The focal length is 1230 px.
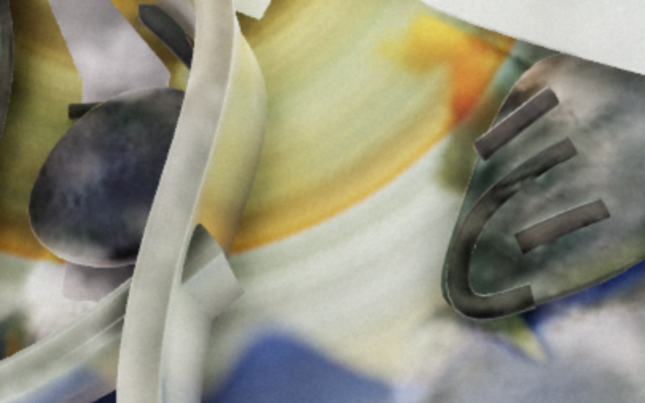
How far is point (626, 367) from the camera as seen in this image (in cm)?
18.5

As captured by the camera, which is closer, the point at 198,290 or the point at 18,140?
the point at 198,290

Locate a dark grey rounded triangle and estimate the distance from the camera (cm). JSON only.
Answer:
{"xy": [594, 156], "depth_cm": 19.8}

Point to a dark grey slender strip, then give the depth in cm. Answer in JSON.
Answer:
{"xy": [155, 13], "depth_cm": 21.3}

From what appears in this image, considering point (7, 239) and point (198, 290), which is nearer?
point (198, 290)

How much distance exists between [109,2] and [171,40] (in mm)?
15

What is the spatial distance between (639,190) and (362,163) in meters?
0.046

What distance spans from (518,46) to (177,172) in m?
0.076

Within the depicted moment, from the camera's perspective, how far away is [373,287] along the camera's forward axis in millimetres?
200

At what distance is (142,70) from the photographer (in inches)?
8.43

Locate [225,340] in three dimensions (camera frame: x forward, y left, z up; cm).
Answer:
(19.9, 1.6, -2.2)

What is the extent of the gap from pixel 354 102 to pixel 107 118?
0.042m

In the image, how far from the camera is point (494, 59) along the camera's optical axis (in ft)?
0.691

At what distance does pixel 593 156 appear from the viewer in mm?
198

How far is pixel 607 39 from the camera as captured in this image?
0.195 m

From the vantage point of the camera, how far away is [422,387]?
19.2 centimetres

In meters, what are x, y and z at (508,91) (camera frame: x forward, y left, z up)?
(0.209, -0.032, 0.019)

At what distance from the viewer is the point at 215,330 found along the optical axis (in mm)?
199

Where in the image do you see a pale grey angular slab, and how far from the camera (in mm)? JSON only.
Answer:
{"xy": [97, 48], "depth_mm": 215}
